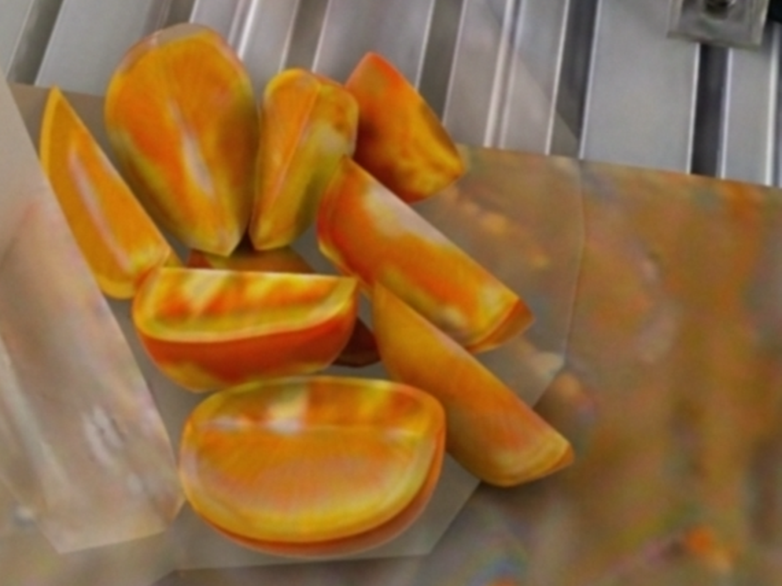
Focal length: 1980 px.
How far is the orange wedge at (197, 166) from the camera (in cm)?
55.8
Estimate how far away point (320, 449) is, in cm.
47.6
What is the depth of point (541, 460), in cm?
48.8
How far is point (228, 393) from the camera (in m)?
0.496
